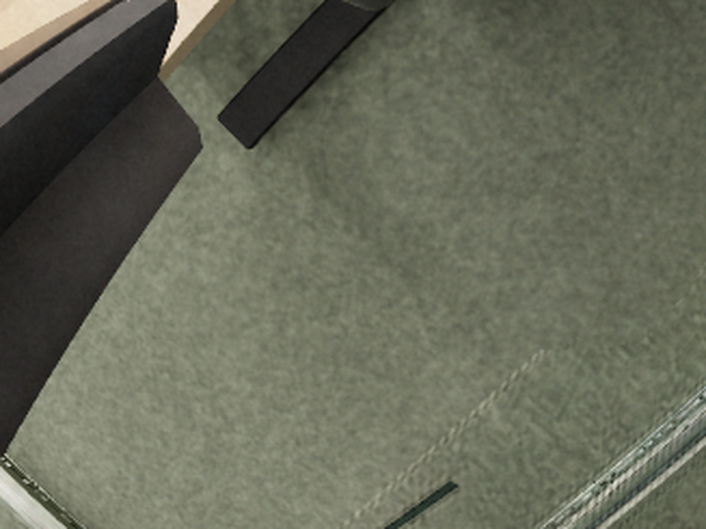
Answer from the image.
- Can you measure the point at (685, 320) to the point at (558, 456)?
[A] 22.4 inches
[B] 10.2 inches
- B
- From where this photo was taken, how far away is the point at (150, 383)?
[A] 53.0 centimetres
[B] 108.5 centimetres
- B
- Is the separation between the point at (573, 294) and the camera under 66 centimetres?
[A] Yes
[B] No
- B
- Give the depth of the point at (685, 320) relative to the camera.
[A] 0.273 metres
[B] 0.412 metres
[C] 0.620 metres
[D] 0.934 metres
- D
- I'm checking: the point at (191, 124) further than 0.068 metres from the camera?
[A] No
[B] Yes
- B
